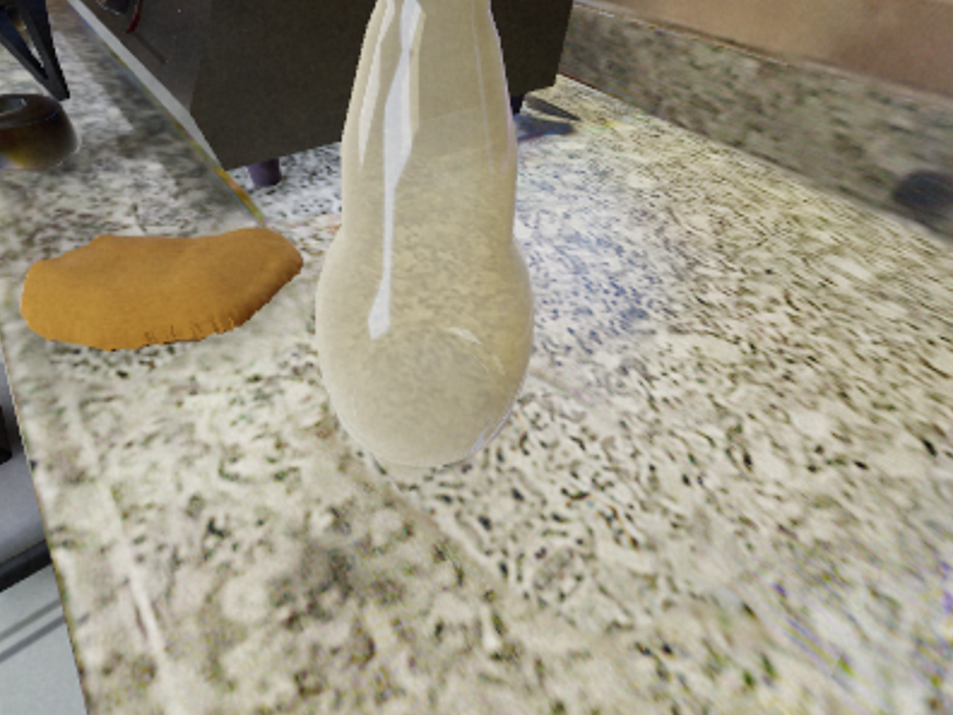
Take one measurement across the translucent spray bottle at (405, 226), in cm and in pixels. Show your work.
Actual span ≈ 5.5 cm
Opposite edges: (339, 226), (515, 226)
Span in the image = 515 − 339 = 176 px
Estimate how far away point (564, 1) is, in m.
0.384
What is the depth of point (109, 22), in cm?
34.1
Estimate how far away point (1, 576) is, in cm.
78.1
